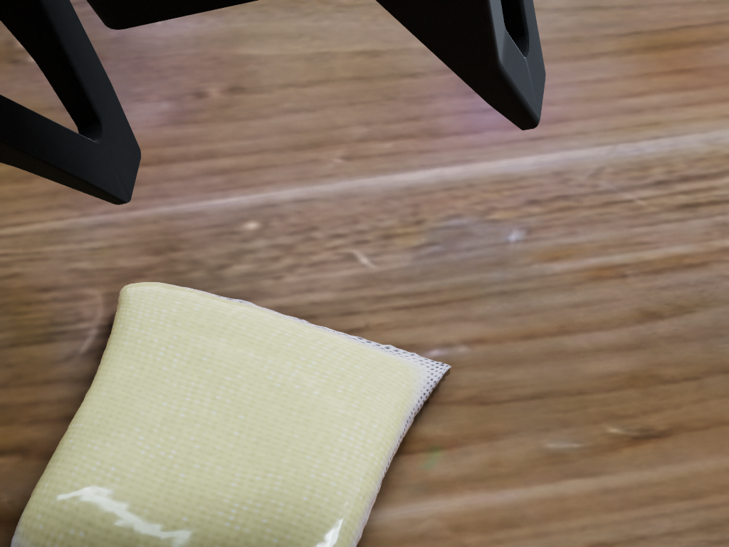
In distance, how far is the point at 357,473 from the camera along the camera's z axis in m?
0.59

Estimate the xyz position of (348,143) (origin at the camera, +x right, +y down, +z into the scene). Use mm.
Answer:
(-4, -34, 685)

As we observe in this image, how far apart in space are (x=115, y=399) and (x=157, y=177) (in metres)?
0.10

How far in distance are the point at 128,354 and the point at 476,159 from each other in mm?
121

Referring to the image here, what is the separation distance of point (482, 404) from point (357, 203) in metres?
0.07

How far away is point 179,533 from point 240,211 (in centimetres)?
11.8

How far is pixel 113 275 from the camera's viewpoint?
656 millimetres

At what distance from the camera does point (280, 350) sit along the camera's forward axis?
61.1 centimetres

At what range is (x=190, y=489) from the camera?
58.4 centimetres

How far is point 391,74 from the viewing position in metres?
0.70

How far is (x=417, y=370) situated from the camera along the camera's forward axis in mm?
620

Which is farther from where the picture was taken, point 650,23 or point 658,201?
point 650,23

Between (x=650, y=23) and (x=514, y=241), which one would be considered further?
(x=650, y=23)

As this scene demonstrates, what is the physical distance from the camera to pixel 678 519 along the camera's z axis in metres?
0.60

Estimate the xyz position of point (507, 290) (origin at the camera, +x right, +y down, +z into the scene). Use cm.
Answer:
(3.6, 0.4, 64.8)

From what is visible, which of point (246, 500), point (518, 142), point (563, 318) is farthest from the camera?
point (518, 142)

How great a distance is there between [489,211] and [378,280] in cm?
3.7

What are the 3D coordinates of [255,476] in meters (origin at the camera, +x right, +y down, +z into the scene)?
(-0.024, 0.046, 0.586)

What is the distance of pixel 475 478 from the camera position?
23.96 inches

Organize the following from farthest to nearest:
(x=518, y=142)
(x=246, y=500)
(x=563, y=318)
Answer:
1. (x=518, y=142)
2. (x=563, y=318)
3. (x=246, y=500)

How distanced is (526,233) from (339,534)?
0.12 metres

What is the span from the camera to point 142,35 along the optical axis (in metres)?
0.72

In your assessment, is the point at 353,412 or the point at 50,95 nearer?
the point at 353,412
